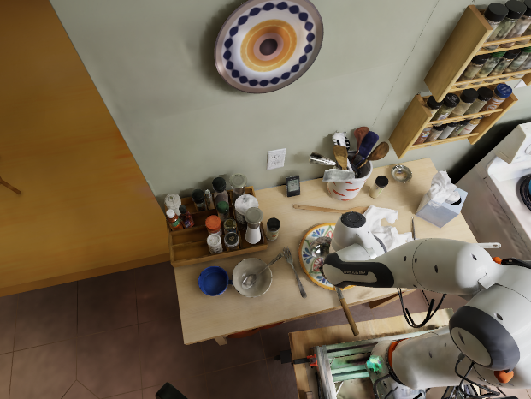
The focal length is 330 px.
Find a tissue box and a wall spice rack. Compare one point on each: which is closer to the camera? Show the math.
Tissue box: at (441, 209), depth ≈ 124.5 cm
Wall spice rack: at (442, 82), depth ≈ 94.9 cm
Compare the depths: 94.9 < 124.5
Closer: wall spice rack
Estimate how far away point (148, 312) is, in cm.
205.2
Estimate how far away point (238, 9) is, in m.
0.659
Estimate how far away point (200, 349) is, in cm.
196.6
